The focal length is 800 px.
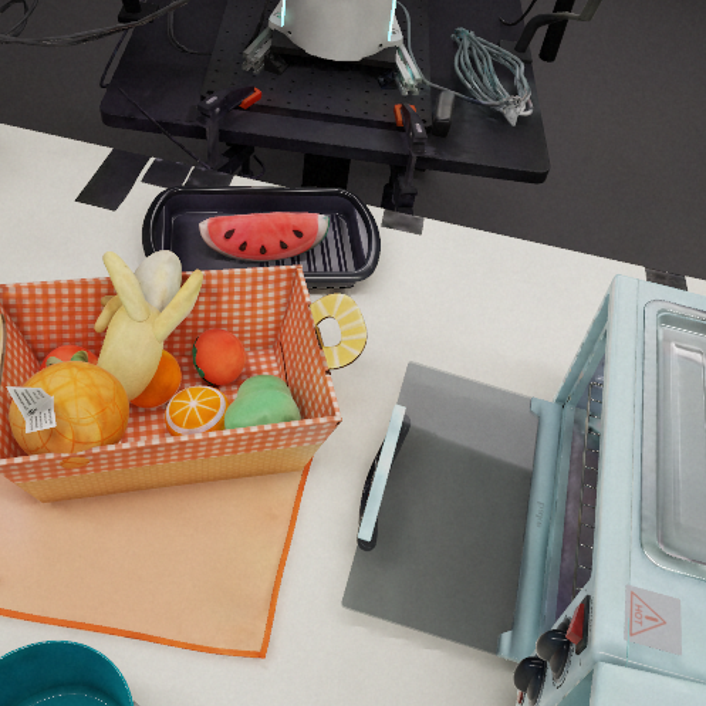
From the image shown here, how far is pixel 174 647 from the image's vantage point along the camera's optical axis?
607 millimetres

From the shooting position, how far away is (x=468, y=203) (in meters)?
2.250

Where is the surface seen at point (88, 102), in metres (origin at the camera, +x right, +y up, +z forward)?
(-0.775, 0.734, 2.339)

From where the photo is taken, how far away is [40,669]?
0.547 m

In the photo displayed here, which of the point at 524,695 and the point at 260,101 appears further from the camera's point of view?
the point at 260,101

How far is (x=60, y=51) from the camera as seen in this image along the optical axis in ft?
8.170

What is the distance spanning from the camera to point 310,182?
1.301 meters

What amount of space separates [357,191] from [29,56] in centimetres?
113.1

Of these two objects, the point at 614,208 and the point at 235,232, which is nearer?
the point at 235,232

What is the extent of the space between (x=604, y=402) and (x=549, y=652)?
0.172 metres

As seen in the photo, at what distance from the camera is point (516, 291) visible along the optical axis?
2.947 ft

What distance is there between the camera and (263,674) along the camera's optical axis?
602mm

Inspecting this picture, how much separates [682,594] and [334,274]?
0.485 meters

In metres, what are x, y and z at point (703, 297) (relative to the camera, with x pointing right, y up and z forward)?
(0.277, 0.044, 0.621)

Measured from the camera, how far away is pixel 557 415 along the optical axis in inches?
28.96

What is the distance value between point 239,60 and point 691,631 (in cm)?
91.4

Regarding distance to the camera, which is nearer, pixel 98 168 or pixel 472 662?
pixel 472 662
